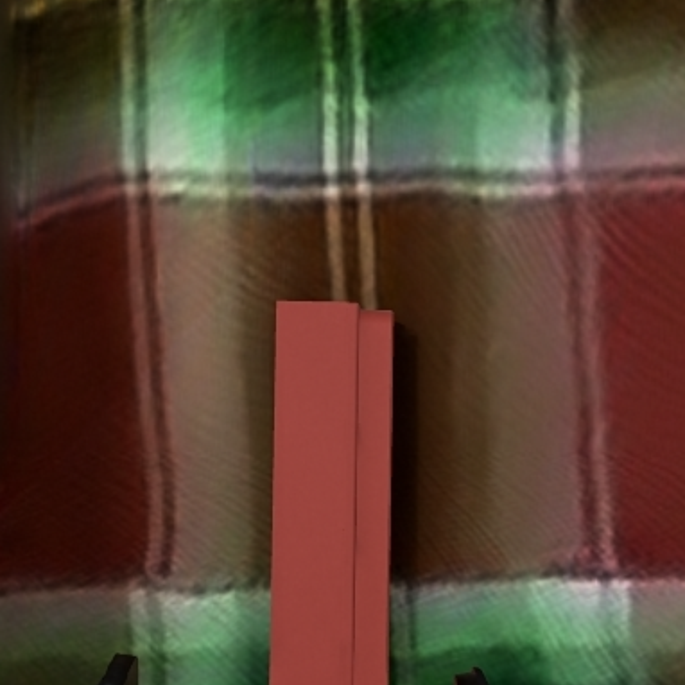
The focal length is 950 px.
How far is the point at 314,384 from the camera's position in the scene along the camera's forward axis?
0.494 ft

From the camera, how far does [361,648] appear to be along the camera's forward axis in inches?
5.93

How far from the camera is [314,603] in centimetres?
15.0

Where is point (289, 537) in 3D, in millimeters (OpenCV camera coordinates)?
(-8, 31, 150)

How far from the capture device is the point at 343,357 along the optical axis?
0.494 ft

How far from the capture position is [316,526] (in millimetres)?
150

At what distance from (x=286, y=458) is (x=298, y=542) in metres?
0.013

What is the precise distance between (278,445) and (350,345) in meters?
0.020

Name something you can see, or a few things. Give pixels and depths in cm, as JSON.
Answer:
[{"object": "long red toy block", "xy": [329, 599], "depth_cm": 15.0}]

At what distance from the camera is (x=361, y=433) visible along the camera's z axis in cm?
15.1

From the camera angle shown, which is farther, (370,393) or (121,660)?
(370,393)

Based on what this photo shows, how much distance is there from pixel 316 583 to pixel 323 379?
0.106 feet

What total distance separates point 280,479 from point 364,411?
0.67 inches

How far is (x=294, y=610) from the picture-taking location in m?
0.150

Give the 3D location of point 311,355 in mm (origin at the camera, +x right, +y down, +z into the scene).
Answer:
(-5, 2, 151)

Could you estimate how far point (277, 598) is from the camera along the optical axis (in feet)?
0.493

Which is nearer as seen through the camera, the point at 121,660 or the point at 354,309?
the point at 121,660
